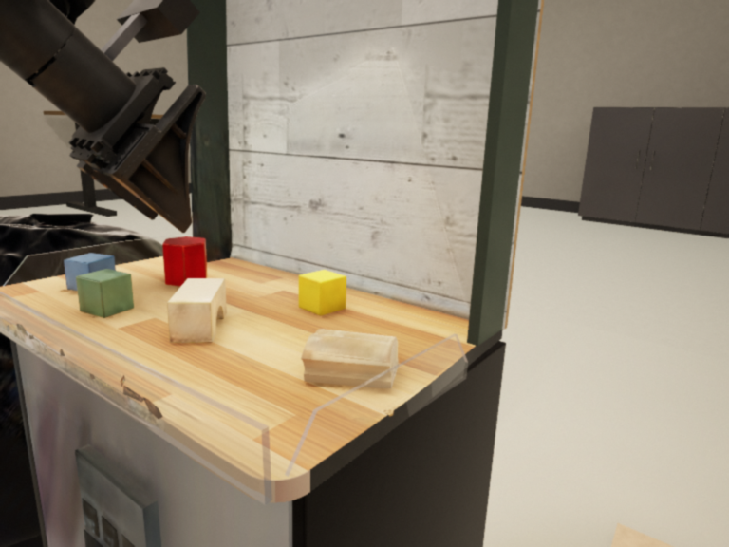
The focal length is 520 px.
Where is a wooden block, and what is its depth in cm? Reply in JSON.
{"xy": [338, 348], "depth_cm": 31.2}
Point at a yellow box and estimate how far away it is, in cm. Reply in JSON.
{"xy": [325, 286], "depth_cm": 42.2}
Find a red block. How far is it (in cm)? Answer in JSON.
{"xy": [178, 260], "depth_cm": 48.3}
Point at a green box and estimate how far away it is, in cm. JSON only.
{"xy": [96, 287], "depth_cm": 40.1}
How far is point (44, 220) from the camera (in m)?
0.783
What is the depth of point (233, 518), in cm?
28.3
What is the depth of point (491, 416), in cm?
42.4
